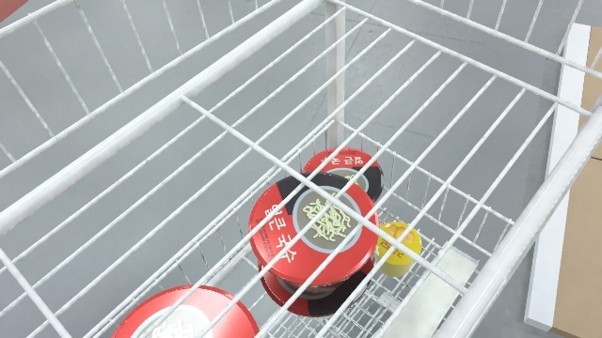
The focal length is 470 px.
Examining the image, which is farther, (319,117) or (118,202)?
(319,117)

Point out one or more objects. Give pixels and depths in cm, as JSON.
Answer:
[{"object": "snack rack", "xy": [473, 316], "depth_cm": 24.1}]

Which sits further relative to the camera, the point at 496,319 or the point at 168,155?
the point at 168,155

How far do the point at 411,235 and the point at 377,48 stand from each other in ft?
3.15

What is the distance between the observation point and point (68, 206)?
109.6cm

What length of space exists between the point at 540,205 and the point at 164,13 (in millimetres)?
1503

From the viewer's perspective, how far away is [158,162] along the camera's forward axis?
3.803ft

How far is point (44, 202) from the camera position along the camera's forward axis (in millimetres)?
312

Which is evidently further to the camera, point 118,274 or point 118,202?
point 118,202

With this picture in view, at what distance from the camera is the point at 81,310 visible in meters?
0.94

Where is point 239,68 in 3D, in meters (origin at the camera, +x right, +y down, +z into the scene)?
(-0.179, -0.293, 1.359)

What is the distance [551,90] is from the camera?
1227 millimetres

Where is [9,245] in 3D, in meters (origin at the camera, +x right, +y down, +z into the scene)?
(-0.646, 0.170, 1.040)

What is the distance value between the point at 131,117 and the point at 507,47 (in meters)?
1.07

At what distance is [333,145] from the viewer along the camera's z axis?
607 mm

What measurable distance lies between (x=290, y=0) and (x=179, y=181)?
2.538 ft

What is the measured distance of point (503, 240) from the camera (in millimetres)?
267

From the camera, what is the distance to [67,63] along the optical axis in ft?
4.66
